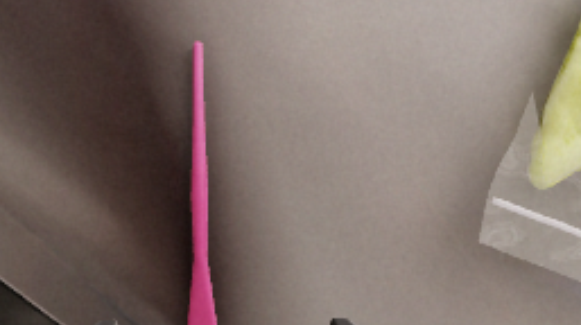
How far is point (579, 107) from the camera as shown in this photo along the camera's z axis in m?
0.197

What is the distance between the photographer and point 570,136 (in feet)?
0.646

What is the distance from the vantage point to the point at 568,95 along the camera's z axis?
199 mm

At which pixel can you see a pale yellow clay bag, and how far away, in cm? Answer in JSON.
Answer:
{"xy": [561, 174], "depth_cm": 19.8}

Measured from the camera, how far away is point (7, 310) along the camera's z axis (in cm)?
65.8
